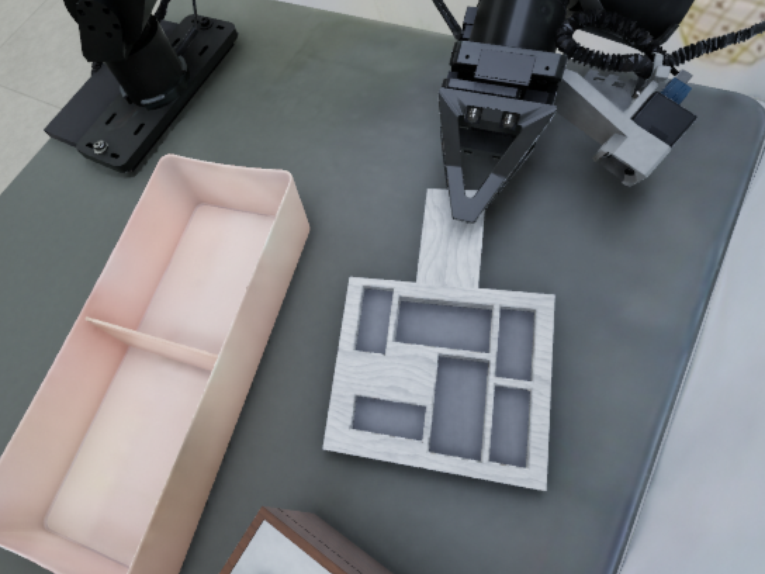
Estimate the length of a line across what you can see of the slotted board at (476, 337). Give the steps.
Actual span: about 13.2 cm
Opposite edges: (343, 316), (552, 349)
Span in pixels = sqrt((552 - 343)^2 + (349 - 316)^2) = 212 px
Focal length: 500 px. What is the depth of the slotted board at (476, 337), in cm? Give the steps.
Distance = focal length * actual span / span in pixels = 500 * 13.2 / 212 = 31.1 cm
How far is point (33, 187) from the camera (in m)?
0.511
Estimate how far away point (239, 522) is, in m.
0.329
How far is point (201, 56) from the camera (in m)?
0.514
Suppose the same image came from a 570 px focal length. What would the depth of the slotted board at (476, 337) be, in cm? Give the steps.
Distance = focal length * actual span / span in pixels = 570 * 13.2 / 212 = 35.5 cm
